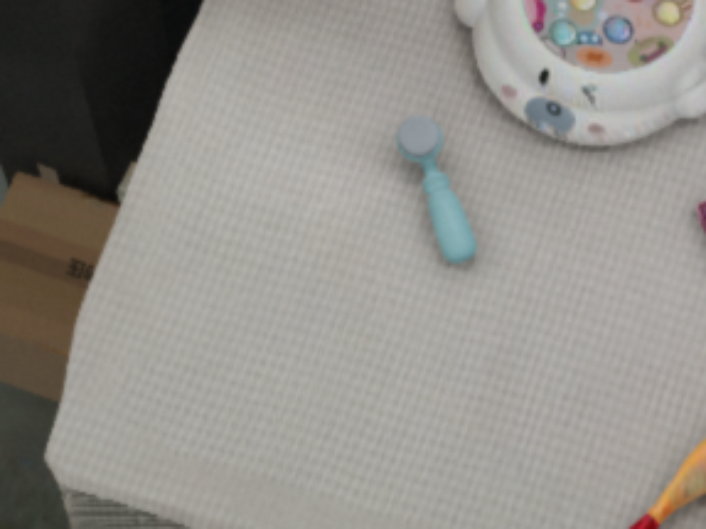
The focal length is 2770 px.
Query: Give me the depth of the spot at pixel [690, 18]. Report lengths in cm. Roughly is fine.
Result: 228 centimeters
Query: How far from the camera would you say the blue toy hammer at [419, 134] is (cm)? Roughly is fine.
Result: 223 centimeters
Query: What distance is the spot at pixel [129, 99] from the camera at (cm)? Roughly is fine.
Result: 273 centimeters
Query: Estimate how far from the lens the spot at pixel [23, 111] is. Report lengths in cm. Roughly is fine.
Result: 271 centimeters
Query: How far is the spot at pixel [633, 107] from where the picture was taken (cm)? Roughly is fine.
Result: 228 centimeters
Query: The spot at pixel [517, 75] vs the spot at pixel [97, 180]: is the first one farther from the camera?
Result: no
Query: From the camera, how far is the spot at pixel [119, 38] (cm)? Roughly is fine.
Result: 261 centimeters
